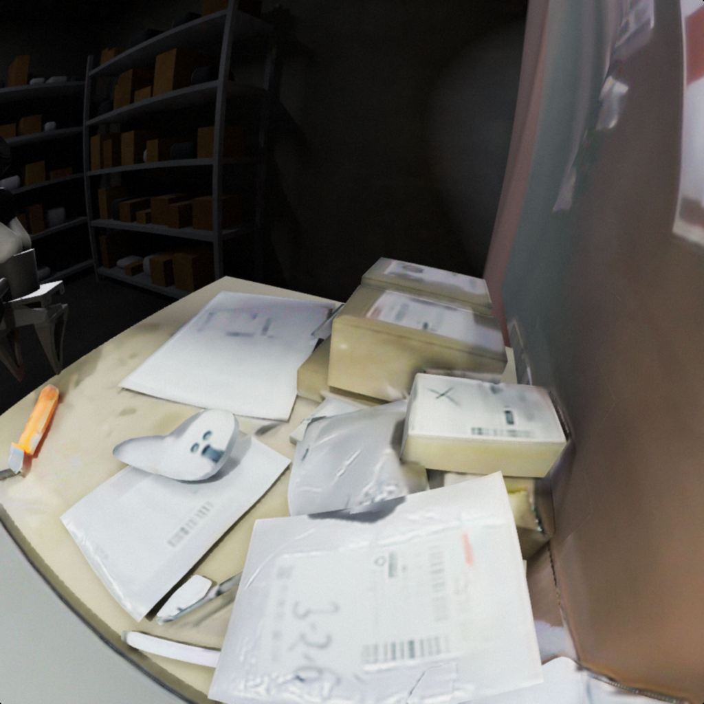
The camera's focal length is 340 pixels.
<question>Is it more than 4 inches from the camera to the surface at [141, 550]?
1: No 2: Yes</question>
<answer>2</answer>
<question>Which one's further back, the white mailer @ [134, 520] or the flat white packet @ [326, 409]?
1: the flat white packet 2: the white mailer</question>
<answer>1</answer>
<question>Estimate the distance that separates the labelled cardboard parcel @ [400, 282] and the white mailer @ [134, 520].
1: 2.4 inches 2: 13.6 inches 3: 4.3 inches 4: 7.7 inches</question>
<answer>2</answer>
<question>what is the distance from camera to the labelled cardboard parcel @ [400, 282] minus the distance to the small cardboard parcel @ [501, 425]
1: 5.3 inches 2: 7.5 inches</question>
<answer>1</answer>
